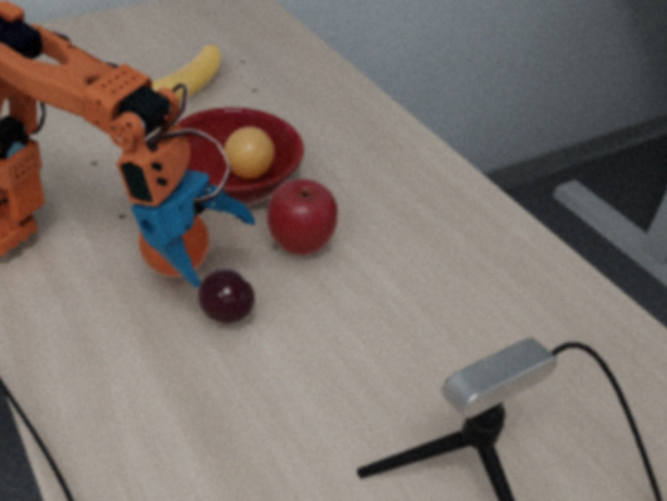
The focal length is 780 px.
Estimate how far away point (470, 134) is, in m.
1.96
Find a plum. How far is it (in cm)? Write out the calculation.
Location: (228, 298)
Edge pixels: (205, 277), (245, 317)
Span in the image = √((245 - 205)² + (317 - 277)²) = 57 px
True span ≈ 5.3 cm
Depth = focal length · true span / span in the image = 780 · 5.3 / 57 = 72.5 cm
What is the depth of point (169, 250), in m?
0.66
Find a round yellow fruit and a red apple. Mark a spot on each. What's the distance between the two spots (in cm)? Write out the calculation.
Round yellow fruit: pixel (246, 162), depth ≈ 89.3 cm
Red apple: pixel (299, 215), depth ≈ 78.6 cm
Difference in the image plane ≈ 8.9 cm
Depth difference = 89.3 - 78.6 = 10.7 cm
Distance = √(difference in the image plane² + depth difference²) = √(8.9² + 10.7²) = 13.9 cm
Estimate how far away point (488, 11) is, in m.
1.72
